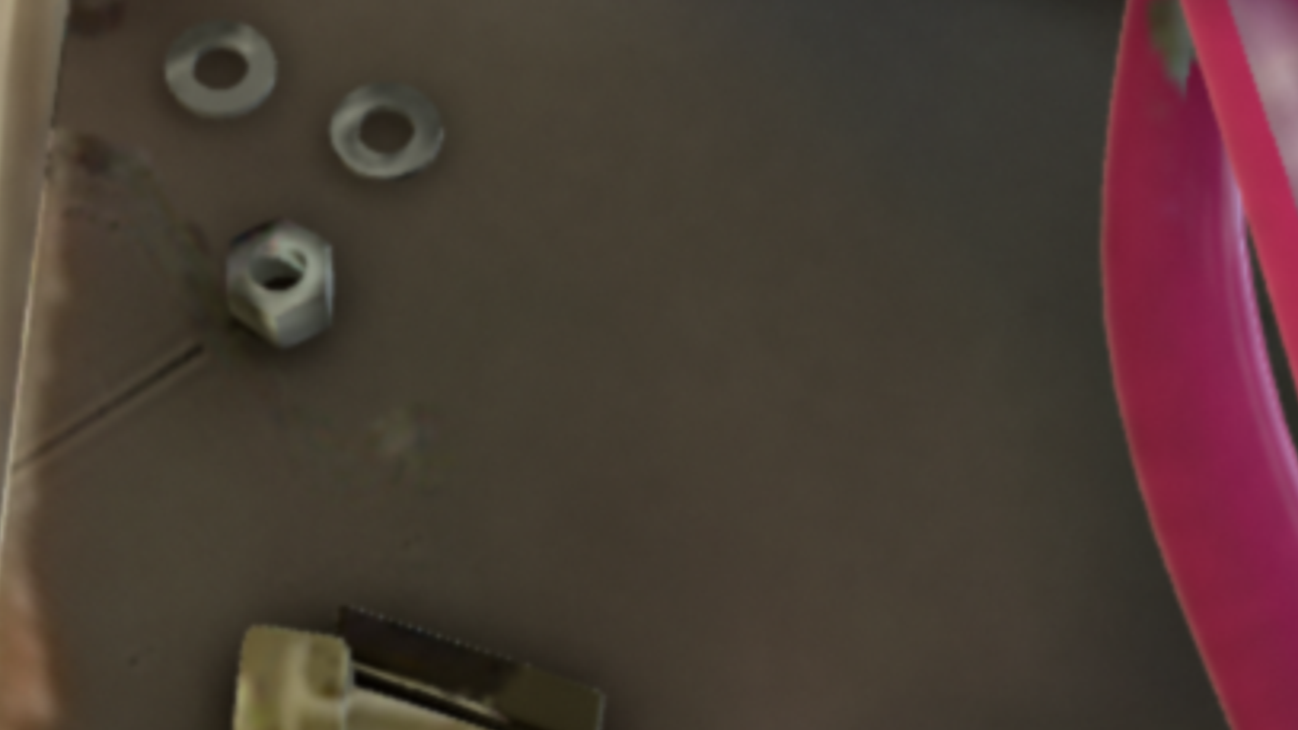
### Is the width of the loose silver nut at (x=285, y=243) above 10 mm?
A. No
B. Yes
B. Yes

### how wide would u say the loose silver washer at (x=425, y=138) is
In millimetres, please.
22 mm

